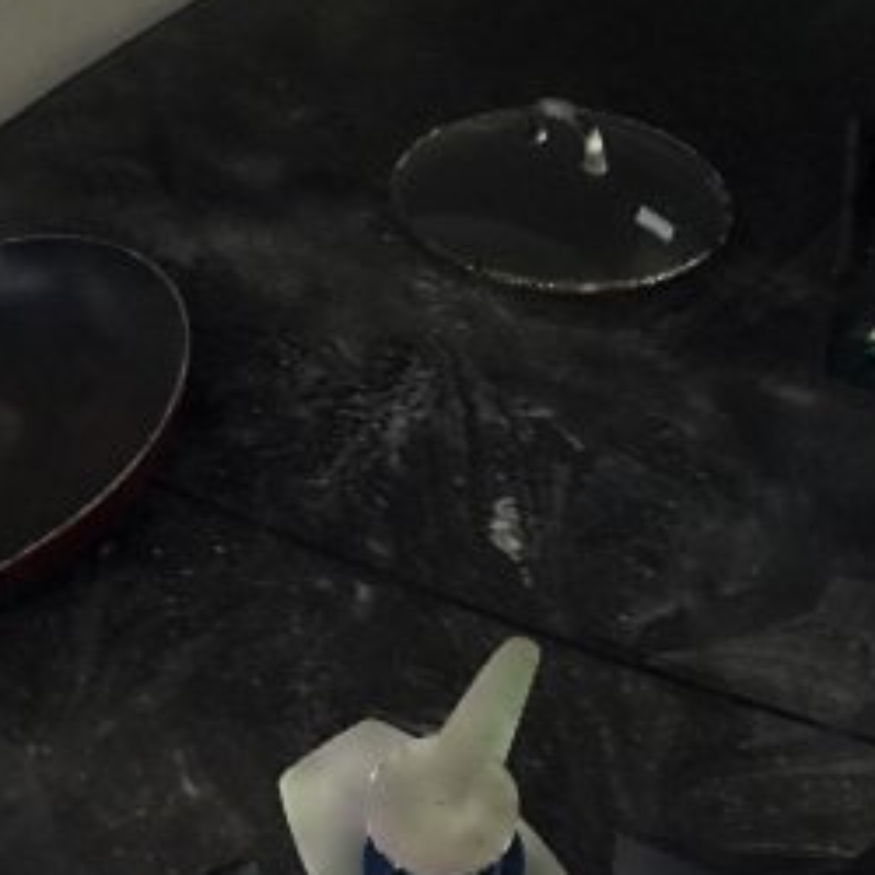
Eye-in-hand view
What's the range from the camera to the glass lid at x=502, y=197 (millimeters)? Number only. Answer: 546
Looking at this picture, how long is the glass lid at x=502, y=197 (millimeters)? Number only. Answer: 235
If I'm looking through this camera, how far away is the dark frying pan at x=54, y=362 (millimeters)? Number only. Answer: 495
